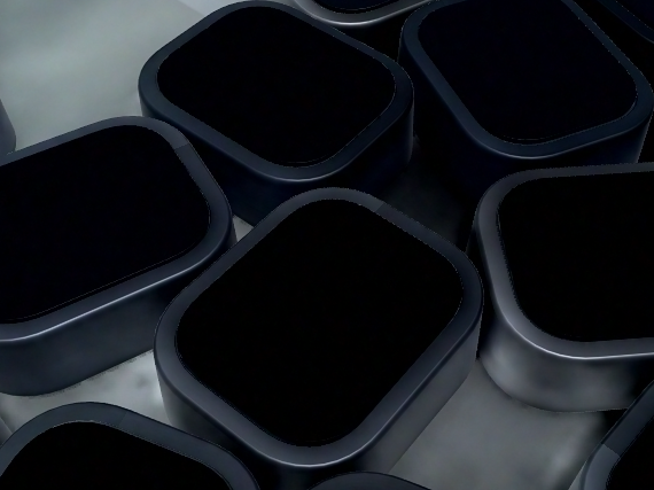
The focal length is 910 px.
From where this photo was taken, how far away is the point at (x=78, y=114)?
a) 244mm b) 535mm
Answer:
a
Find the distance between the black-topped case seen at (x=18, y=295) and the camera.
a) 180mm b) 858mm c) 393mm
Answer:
a
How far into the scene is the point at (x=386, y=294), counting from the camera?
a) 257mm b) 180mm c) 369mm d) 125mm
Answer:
b
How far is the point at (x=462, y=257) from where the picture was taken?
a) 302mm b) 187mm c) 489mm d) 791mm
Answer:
b
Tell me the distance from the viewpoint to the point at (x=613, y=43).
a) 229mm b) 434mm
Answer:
a
